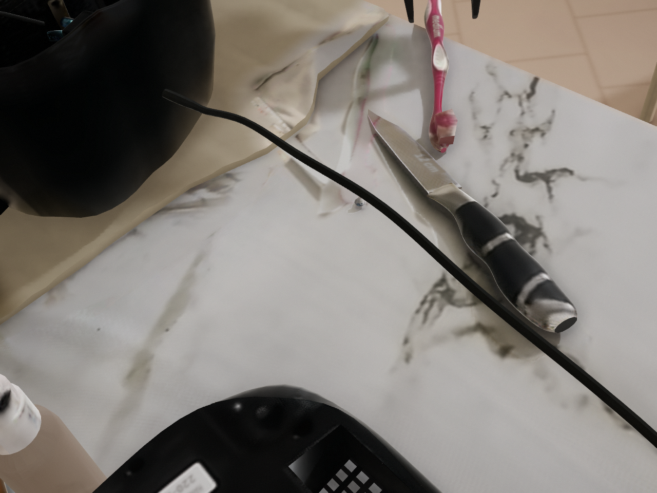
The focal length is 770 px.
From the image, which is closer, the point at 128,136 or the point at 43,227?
the point at 128,136

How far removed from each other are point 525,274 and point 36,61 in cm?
27.0

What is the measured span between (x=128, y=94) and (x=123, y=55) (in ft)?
0.079

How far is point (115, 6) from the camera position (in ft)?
1.303

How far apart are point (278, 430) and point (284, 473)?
0.022 meters

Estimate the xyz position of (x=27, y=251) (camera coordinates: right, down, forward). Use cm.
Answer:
(-19.0, 0.3, 48.8)

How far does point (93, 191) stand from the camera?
45.1 centimetres

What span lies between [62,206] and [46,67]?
0.107 m

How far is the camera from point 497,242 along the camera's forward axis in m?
0.431

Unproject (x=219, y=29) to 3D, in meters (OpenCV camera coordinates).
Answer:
(-0.088, -0.175, 0.622)

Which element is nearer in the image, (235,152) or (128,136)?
(128,136)

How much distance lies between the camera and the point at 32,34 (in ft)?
1.393

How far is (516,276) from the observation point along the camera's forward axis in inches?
16.25

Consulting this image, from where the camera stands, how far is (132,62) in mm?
422

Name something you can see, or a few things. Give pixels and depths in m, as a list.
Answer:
- black cord [422,241]: 0.366 m
- pink toothbrush [441,125]: 0.503 m
- kitchen knife [546,309]: 0.398 m

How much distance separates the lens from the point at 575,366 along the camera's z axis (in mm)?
328

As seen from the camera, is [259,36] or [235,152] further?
[259,36]

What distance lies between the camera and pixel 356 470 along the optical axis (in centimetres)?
34.2
